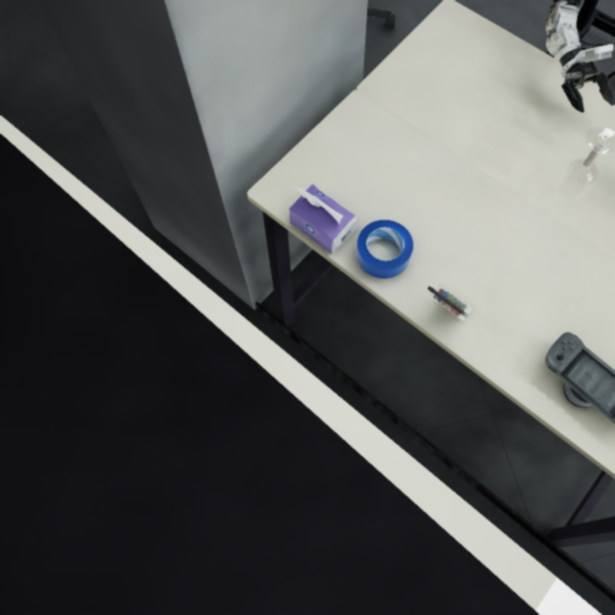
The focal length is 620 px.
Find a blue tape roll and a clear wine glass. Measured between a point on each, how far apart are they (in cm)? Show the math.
Blue tape roll: pixel (378, 271), depth ≈ 131.9 cm
Clear wine glass: pixel (578, 185), depth ≈ 135.6 cm
Offset across the image ≈ 47.7 cm
Depth offset = 135.6 - 131.9 = 3.7 cm
Straight-line distance = √(offset across the image² + depth offset²) = √(47.7² + 3.7²) = 47.8 cm
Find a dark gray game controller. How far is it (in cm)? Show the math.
Position in the image: (595, 377)
Edge pixels: (576, 392), (603, 360)
Apparent size = √((603 - 576)² + (392 - 360)²) = 42 px
Actual size ≈ 8.3 cm
Distance from the camera = focal length · actual size / apparent size = 620 · 8.3 / 42 = 122.5 cm
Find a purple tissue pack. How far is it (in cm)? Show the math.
Position in the image: (334, 222)
Edge pixels: (296, 200), (347, 238)
Apparent size = √((347 - 296)² + (238 - 200)²) = 64 px
Actual size ≈ 13.8 cm
Distance from the camera = focal length · actual size / apparent size = 620 · 13.8 / 64 = 133.7 cm
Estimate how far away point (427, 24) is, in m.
1.625
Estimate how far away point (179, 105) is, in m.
1.279
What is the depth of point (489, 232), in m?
1.386
